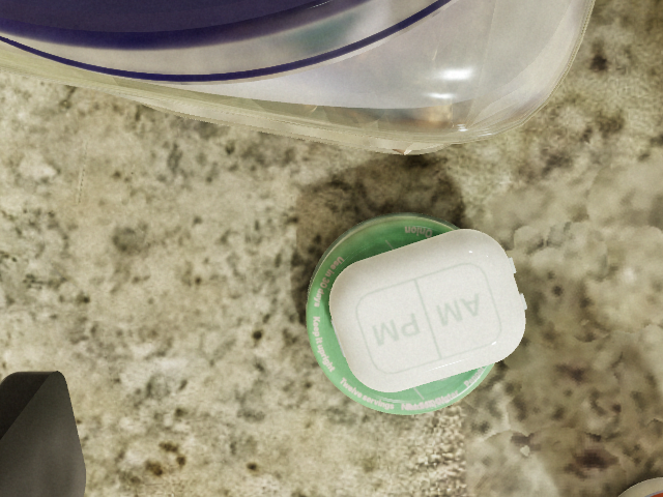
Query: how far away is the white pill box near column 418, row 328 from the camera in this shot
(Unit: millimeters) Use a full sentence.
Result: The distance from the camera to the white pill box near column 418, row 328 is 198 mm.
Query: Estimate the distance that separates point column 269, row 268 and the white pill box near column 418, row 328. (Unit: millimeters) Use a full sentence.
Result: distance from point column 269, row 268 to the white pill box near column 418, row 328 is roughly 67 mm
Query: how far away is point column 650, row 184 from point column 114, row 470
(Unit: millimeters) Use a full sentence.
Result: A string stretched from point column 114, row 470 to point column 650, row 184 would measure 231 mm.
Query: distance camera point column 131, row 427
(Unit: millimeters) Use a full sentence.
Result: From the lens, point column 131, row 427 is about 251 mm away.
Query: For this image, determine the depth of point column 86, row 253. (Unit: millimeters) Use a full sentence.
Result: The picture puts point column 86, row 253 at a depth of 243 mm.
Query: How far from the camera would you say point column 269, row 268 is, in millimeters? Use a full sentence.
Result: The z-distance from the camera to point column 269, row 268 is 238 mm.
